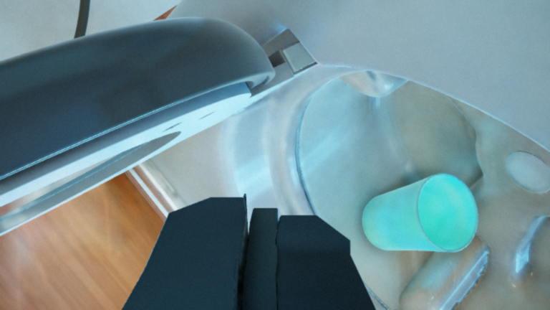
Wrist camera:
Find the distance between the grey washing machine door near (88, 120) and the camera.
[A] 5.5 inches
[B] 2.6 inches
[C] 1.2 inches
[A] 5.5 inches
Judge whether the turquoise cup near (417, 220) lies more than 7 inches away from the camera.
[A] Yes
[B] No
[A] Yes
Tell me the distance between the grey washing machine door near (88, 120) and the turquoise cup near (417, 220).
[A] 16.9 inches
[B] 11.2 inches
[B] 11.2 inches
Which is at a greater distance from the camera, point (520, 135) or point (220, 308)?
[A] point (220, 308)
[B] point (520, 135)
[B] point (520, 135)
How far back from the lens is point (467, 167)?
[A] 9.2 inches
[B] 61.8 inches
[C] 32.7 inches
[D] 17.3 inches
[D] 17.3 inches
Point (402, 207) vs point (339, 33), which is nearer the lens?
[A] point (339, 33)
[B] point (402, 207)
[A] point (339, 33)
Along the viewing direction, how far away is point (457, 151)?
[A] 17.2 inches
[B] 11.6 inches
[A] 17.2 inches
